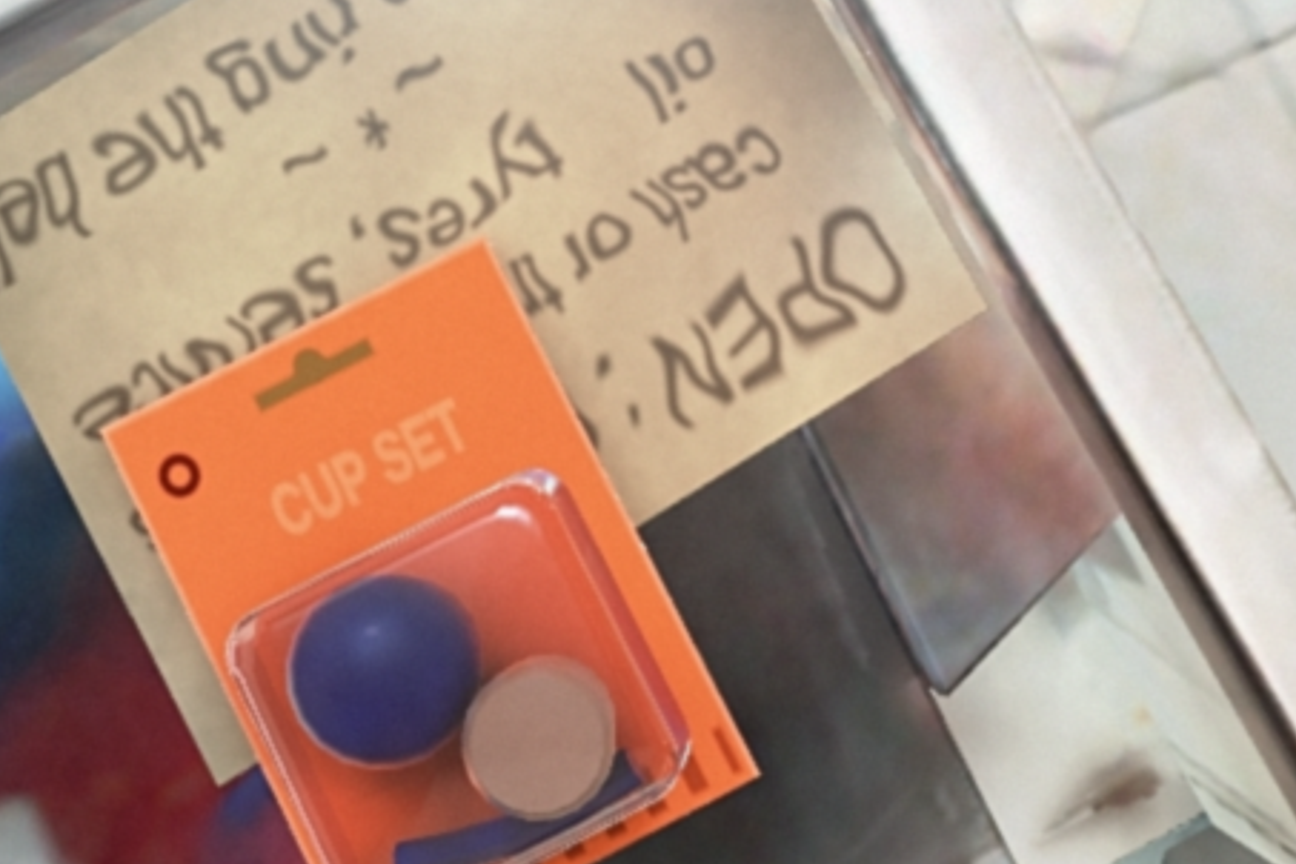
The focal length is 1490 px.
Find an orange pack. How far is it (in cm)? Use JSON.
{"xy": [430, 513], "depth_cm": 29.4}
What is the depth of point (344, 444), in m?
0.30
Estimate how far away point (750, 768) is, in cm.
28.9
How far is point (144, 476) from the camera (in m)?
0.30
